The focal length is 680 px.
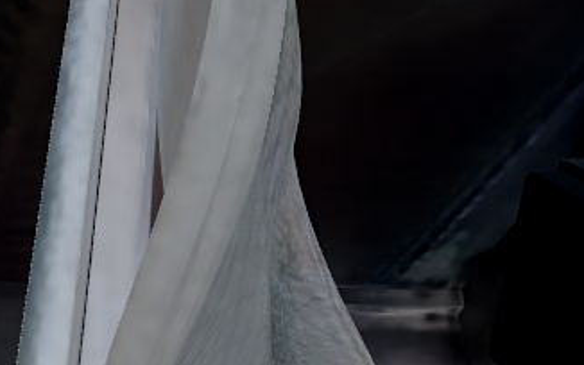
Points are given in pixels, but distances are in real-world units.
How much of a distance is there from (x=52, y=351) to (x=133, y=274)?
0.03 metres

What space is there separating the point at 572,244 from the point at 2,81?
360mm

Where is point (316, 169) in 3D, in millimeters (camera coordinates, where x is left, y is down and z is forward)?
(-13, -7, 462)

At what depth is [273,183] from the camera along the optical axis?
105 mm

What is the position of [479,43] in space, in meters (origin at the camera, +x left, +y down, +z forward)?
(-0.087, -0.065, 0.380)

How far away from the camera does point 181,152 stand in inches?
2.92

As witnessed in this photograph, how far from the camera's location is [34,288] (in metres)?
0.17

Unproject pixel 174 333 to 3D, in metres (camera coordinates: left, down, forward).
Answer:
(0.013, 0.017, 0.076)

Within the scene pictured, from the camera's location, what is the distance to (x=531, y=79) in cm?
40.5

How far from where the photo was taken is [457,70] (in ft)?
1.29

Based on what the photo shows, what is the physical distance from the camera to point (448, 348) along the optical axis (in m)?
0.61

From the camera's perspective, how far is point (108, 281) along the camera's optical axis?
17.4 centimetres

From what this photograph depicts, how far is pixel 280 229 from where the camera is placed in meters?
0.12

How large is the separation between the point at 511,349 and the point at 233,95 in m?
0.04

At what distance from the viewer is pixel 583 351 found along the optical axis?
6.8 centimetres
